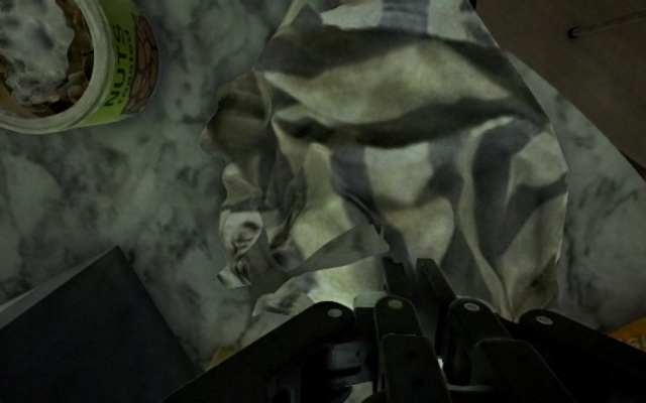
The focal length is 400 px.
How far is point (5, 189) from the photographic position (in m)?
0.277

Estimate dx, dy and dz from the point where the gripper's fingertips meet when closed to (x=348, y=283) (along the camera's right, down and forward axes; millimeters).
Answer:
(-22, 4, 9)

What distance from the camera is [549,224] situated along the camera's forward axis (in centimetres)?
22.8

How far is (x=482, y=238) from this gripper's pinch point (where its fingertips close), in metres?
0.074

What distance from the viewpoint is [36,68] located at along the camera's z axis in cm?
20.3

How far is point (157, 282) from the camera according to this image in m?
0.290

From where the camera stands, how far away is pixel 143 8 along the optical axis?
0.242 m

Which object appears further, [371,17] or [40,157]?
[40,157]

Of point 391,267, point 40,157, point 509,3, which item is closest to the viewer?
point 391,267

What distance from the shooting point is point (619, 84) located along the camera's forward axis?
3.061 feet

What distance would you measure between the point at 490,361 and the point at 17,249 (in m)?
0.323

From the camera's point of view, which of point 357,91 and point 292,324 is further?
point 357,91

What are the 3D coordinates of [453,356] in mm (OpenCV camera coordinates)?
(39, 46, 120)

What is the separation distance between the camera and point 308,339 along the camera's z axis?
102mm

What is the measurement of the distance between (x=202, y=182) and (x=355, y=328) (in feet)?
0.608

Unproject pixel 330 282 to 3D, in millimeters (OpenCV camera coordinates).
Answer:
(3, 36, 181)

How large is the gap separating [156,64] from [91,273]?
13.4 centimetres

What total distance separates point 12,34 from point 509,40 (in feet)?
3.172

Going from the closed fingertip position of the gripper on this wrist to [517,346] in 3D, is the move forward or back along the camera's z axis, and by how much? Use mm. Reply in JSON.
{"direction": "back", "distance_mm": 72}

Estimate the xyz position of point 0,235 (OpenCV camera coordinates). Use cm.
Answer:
(-22.9, 2.4, 28.6)

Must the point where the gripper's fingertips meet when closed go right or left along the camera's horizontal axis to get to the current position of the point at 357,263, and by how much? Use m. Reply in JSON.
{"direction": "left", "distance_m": 0.019}

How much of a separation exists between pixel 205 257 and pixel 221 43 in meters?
0.142

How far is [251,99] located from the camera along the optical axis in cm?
23.3

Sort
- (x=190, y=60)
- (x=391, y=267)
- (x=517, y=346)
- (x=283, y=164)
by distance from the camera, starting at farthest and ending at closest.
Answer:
(x=190, y=60) > (x=283, y=164) > (x=391, y=267) > (x=517, y=346)

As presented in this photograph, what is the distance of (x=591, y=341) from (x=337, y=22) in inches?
5.68

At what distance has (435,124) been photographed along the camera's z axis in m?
0.180

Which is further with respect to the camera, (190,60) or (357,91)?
(190,60)
